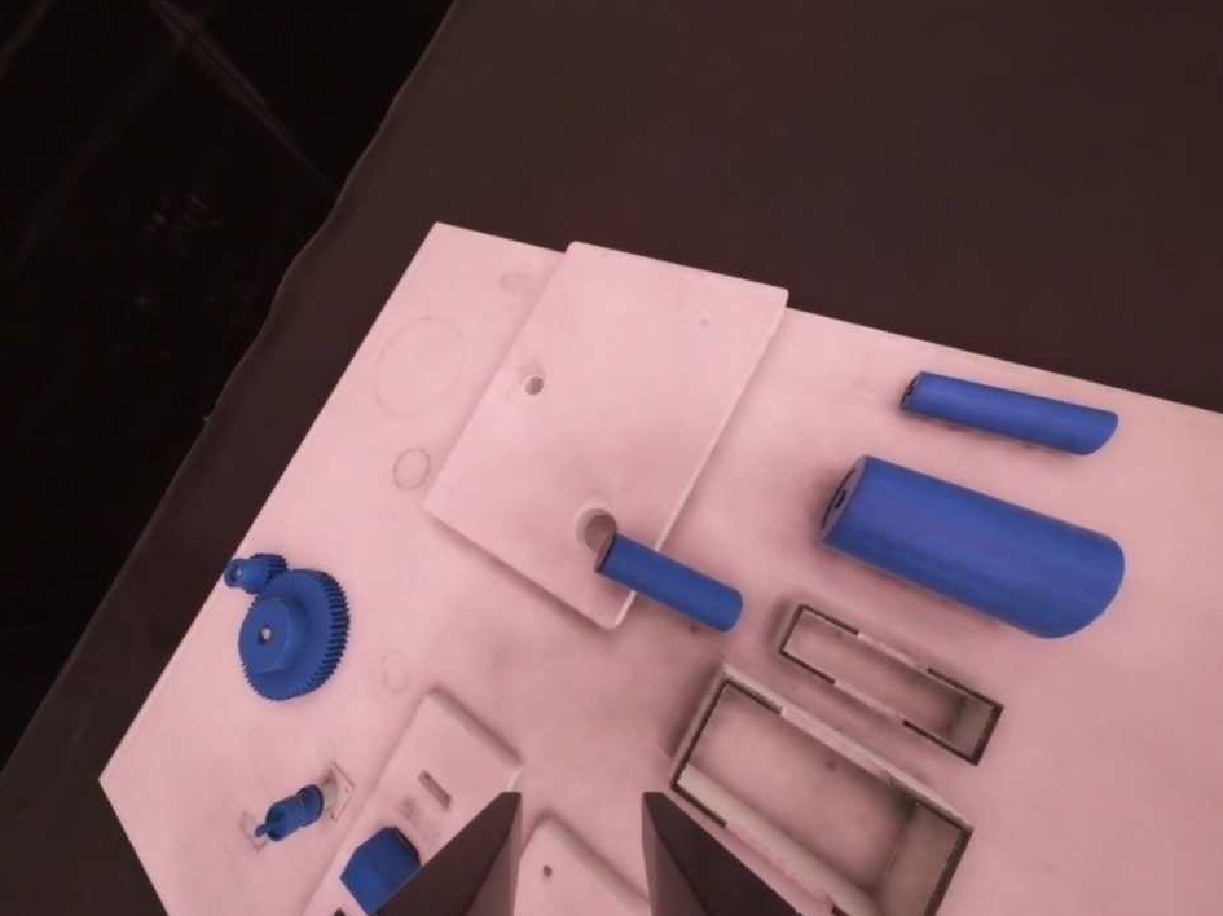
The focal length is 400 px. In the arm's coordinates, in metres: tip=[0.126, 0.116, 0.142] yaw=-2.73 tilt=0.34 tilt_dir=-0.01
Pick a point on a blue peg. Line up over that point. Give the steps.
Blue peg: pixel (721, 610)
Spot straight below the gripper: (641, 710)
Gap right in the image ≈ 0.030 m
Gap up in the image ≈ 0.037 m
Image right, in the arm's axes = (cos(yaw), sin(yaw)) = (cos(-2.73), sin(-2.73)) = (-0.916, -0.400)
Image up, in the arm's axes = (-sin(yaw), cos(yaw)) = (0.400, -0.916)
Move = gap right * image right + gap up * image up = 0.030 * (-0.916, -0.400) + 0.037 * (0.400, -0.916) = (-0.013, -0.046) m
Target = tip + move = (0.126, 0.116) + (-0.013, -0.046) = (0.113, 0.070) m
Distance to move = sqrt((-0.013)^2 + (-0.046)^2) = 0.048 m
Lined up before the move (within 0.02 m)? 0.048 >= 0.02, so no
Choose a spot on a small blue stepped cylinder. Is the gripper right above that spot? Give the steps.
Small blue stepped cylinder: pixel (308, 797)
Spot straight below the gripper: (641, 710)
Gap right in the image ≈ -0.138 m
Gap up in the image ≈ -0.040 m
Image right, in the arm's axes = (cos(yaw), sin(yaw)) = (cos(-2.73), sin(-2.73)) = (-0.916, -0.400)
Image up, in the arm's axes = (-sin(yaw), cos(yaw)) = (0.400, -0.916)
Move = gap right * image right + gap up * image up = -0.138 * (-0.916, -0.400) + (-0.040) * (0.400, -0.916) = (0.110, 0.092) m
Target = tip + move = (0.126, 0.116) + (0.110, 0.092) = (0.236, 0.208) m
Distance to move = sqrt(0.110^2 + 0.092^2) = 0.143 m
Lined up (within 0.02 m)? 0.143 >= 0.02, so no
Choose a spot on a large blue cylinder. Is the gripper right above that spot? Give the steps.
Large blue cylinder: pixel (924, 519)
Spot straight below the gripper: (641, 710)
Gap right in the image ≈ 0.085 m
Gap up in the image ≈ 0.062 m
Image right, in the arm's axes = (cos(yaw), sin(yaw)) = (cos(-2.73), sin(-2.73)) = (-0.916, -0.400)
Image up, in the arm's axes = (-sin(yaw), cos(yaw)) = (0.400, -0.916)
Move = gap right * image right + gap up * image up = 0.085 * (-0.916, -0.400) + 0.062 * (0.400, -0.916) = (-0.053, -0.091) m
Target = tip + move = (0.126, 0.116) + (-0.053, -0.091) = (0.073, 0.025) m
Distance to move = sqrt((-0.053)^2 + (-0.091)^2) = 0.105 m
Lined up (within 0.02 m)? 0.105 >= 0.02, so no
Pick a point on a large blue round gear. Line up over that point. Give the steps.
Large blue round gear: pixel (316, 630)
Spot straight below the gripper: (641, 710)
Gap right in the image ≈ -0.155 m
Gap up in the image ≈ 0.024 m
Image right, in the arm's axes = (cos(yaw), sin(yaw)) = (cos(-2.73), sin(-2.73)) = (-0.916, -0.400)
Image up, in the arm's axes = (-sin(yaw), cos(yaw)) = (0.400, -0.916)
Move = gap right * image right + gap up * image up = -0.155 * (-0.916, -0.400) + 0.024 * (0.400, -0.916) = (0.152, 0.040) m
Target = tip + move = (0.126, 0.116) + (0.152, 0.040) = (0.278, 0.156) m
Distance to move = sqrt(0.152^2 + 0.040^2) = 0.157 m
Lined up before the move (within 0.02 m)? 0.157 >= 0.02, so no
